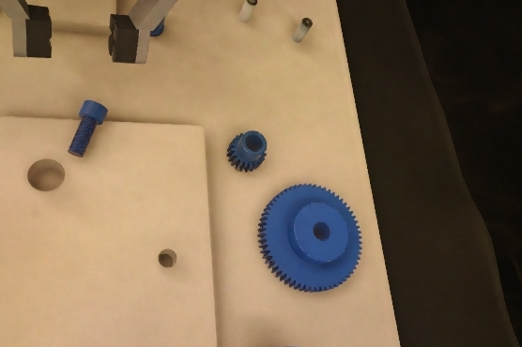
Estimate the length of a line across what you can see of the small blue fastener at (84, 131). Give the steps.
Real span ~ 2.9 cm
Endpoints: (74, 155), (97, 102)
Span in pixels = sqrt((97 - 74)**2 + (155 - 102)**2) = 58 px
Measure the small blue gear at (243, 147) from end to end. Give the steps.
Real span ~ 2.2 cm
Endpoints: (233, 138), (261, 163)
Span in pixels = sqrt((261 - 233)**2 + (163 - 138)**2) = 38 px
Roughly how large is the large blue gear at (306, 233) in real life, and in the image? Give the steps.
Real span ~ 6.2 cm
Endpoints: (281, 191), (338, 286)
Span in pixels = sqrt((338 - 281)**2 + (286 - 191)**2) = 111 px
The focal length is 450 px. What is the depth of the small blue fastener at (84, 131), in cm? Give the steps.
Depth = focal length * real span / span in pixels = 450 * 2.9 / 58 = 22.5 cm
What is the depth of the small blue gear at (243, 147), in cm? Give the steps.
Depth = focal length * real span / span in pixels = 450 * 2.2 / 38 = 26.1 cm
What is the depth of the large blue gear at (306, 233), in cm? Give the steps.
Depth = focal length * real span / span in pixels = 450 * 6.2 / 111 = 25.1 cm
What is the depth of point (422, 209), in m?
0.304
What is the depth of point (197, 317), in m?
0.220
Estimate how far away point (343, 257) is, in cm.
25.8
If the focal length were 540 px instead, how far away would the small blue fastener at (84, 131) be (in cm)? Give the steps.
Depth = focal length * real span / span in pixels = 540 * 2.9 / 58 = 27.0 cm
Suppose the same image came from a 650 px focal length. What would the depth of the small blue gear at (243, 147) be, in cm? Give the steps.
Depth = focal length * real span / span in pixels = 650 * 2.2 / 38 = 37.6 cm
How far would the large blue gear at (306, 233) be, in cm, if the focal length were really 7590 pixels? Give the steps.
Depth = focal length * real span / span in pixels = 7590 * 6.2 / 111 = 423.9 cm
